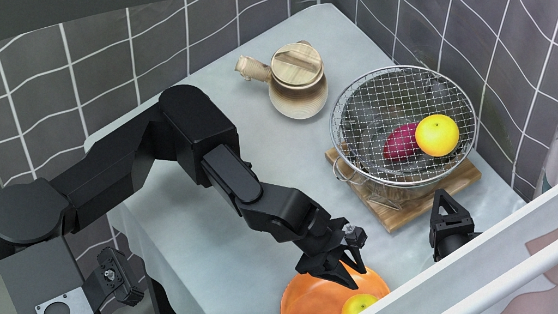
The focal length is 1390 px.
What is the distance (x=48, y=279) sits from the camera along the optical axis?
2.115 metres

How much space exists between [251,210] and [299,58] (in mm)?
492

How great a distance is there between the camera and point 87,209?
7.413 feet

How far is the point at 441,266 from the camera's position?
148.5cm

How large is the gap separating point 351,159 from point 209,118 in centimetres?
27.7

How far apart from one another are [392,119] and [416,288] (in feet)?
3.363

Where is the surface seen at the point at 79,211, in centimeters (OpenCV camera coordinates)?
(-32.1, 8.7, 224.7)

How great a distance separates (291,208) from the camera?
86.67 inches

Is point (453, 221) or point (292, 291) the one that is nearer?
point (453, 221)

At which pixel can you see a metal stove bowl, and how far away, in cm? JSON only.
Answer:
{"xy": [381, 191], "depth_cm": 252.3}

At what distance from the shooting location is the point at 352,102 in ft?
8.277

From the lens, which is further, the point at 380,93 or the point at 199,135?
the point at 380,93

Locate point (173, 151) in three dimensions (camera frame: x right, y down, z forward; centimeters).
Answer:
(-18.3, -0.9, 241.7)

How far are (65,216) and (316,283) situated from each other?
0.497 m

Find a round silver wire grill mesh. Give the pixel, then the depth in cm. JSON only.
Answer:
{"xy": [330, 120], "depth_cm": 247.2}

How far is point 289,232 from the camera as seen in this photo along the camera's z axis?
2.197 metres

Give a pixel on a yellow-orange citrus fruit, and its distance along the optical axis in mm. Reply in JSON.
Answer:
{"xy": [430, 132], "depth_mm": 2383}

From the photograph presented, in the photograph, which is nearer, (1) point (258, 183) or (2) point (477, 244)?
(2) point (477, 244)

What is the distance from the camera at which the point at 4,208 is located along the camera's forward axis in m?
2.190

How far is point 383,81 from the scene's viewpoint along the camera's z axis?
254.9cm
